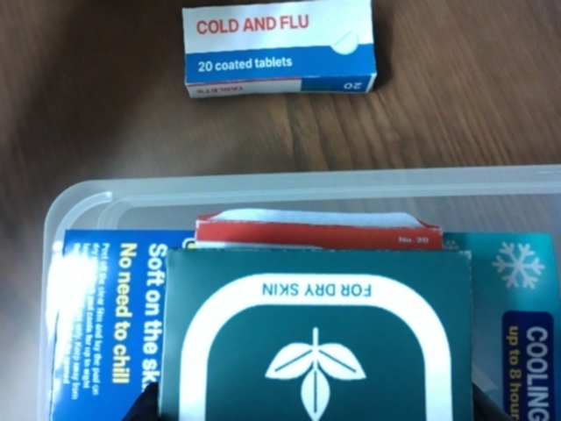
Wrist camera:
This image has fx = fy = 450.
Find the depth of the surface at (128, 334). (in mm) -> 154 millimeters
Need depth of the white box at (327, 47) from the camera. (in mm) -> 275 millimeters
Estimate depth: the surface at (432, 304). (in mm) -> 87 millimeters
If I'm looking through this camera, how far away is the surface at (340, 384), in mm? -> 85 millimeters
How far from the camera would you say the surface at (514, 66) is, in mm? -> 303 millimeters
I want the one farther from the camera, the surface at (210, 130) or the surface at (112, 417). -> the surface at (210, 130)
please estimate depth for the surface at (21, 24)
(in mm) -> 310 millimeters
